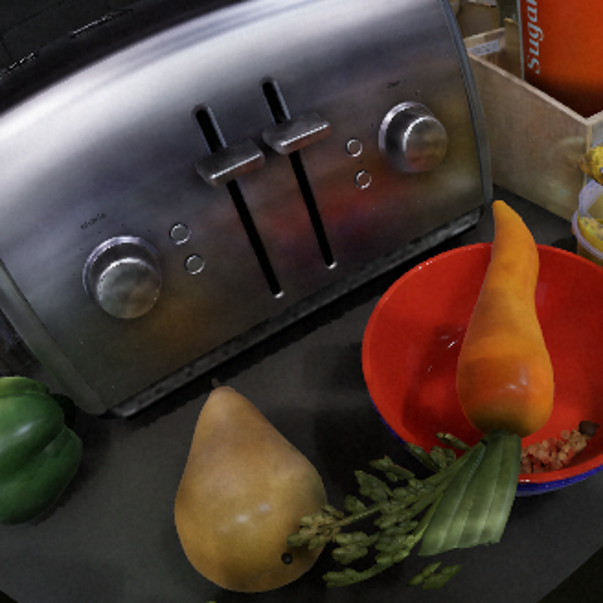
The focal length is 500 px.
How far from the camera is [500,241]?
232 millimetres

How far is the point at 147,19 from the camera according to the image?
20.7 centimetres

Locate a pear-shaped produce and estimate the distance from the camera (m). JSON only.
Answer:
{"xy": [223, 508], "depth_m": 0.170}

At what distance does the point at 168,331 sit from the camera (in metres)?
0.25

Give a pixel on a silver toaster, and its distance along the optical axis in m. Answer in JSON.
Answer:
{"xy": [83, 164], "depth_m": 0.203}

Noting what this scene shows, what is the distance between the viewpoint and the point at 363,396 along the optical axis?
0.27 meters

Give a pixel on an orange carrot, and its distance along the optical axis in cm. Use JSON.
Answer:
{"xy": [491, 361], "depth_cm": 17.0}

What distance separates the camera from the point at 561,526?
18.7 centimetres

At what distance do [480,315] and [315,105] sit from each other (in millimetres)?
127

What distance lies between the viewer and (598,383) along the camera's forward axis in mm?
221

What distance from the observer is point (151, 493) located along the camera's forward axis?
0.840 feet

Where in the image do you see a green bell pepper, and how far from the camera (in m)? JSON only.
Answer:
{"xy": [28, 467], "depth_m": 0.227}

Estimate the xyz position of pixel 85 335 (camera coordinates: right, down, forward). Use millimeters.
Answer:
(-108, 15, 232)

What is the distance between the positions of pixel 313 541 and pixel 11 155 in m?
0.20

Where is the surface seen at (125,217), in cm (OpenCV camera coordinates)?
(-8.1, -4.0, 21.8)

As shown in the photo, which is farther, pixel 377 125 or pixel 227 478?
pixel 377 125

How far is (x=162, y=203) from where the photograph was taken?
223 millimetres

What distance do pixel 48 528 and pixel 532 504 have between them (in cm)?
27.1

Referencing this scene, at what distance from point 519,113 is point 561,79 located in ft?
0.14

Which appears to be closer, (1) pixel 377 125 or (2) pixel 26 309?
(2) pixel 26 309

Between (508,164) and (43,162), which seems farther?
(508,164)
